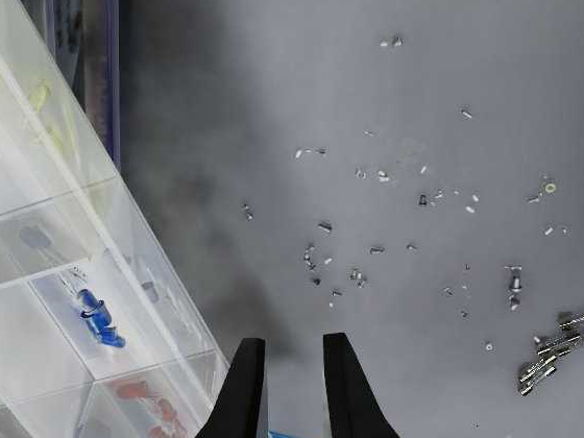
1. Please estimate how far the spot at (272, 70) lies from the blue plastic capsules at (95, 323). (in m) Answer in JSON.
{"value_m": 0.107}
2. what depth is the blue plastic capsules at (95, 323) at
(in m) Answer in JSON.
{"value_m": 0.240}
3. depth of the spot at (513, 382) relative to the spot at (215, 189), how much more
(in m) Answer in JSON.
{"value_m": 0.053}
4. So how far away from us is the spot at (272, 70) in this picture? (in m) Answer in JSON.
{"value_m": 0.280}
